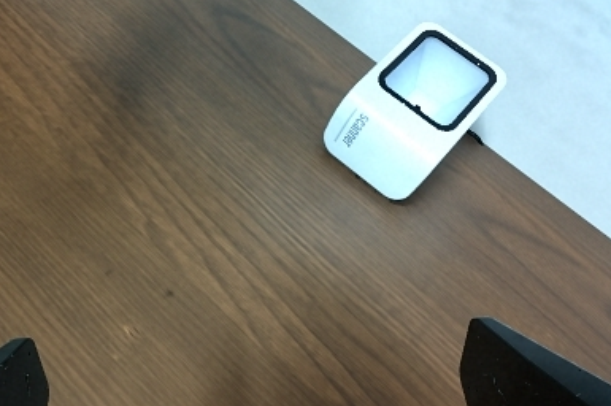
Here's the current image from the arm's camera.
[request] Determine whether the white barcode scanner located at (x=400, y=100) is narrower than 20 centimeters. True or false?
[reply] true
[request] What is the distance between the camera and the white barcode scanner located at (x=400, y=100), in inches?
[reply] 17 inches
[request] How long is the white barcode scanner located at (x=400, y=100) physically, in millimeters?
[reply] 144 millimeters
